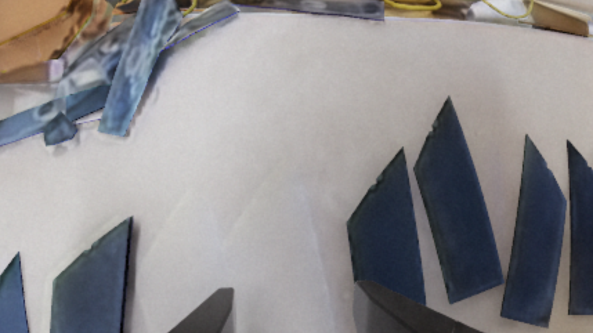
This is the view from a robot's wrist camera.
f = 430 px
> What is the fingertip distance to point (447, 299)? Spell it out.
Two inches
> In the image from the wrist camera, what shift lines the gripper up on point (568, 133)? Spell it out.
Right five inches / up two inches
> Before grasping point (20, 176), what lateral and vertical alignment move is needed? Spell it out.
Left four inches / up one inch
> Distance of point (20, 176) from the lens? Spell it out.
Five inches
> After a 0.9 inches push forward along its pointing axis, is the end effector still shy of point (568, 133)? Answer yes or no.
Yes
